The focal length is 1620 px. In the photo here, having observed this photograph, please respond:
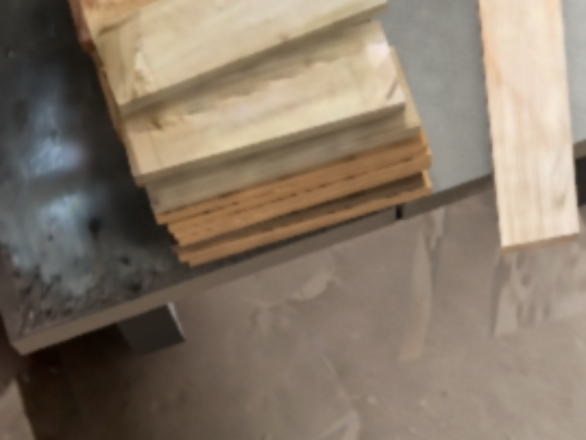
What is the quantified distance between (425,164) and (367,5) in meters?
0.187

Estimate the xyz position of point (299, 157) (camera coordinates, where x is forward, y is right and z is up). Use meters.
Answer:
(1.449, 0.006, 0.055)

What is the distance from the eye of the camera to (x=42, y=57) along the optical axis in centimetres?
169.6

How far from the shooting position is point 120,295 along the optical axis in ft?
5.312

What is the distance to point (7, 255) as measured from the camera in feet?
5.366

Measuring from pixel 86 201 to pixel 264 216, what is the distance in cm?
21.0

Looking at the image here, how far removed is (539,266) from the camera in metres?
2.438

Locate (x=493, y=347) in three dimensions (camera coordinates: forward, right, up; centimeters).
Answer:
(240.6, 29.0, -18.5)

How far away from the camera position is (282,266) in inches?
96.60

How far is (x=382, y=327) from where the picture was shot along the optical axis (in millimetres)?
2421

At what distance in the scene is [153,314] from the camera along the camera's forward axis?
222.9 cm

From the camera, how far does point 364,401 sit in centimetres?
239.1
